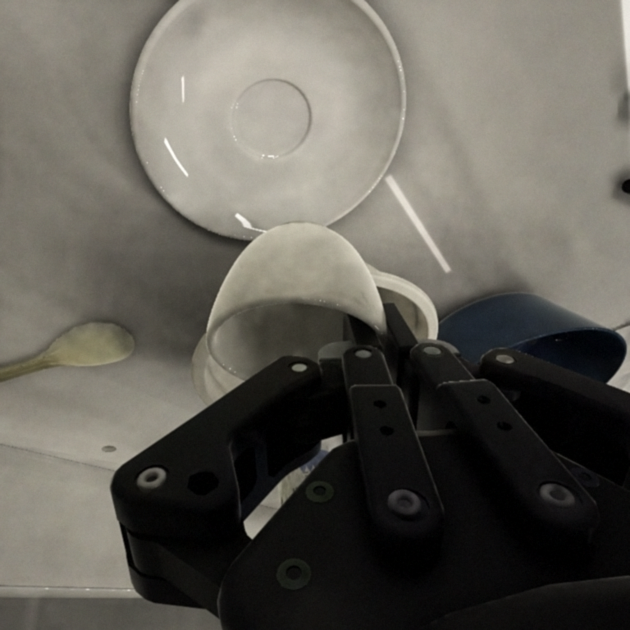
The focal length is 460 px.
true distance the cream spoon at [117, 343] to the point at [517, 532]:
10.9 inches
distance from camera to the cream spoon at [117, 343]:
11.8 inches
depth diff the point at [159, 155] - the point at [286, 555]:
5.1 inches
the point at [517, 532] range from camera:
3.0 inches
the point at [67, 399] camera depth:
13.4 inches
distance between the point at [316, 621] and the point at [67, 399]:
13.2 inches
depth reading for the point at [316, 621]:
2.4 inches
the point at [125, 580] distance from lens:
15.4 inches
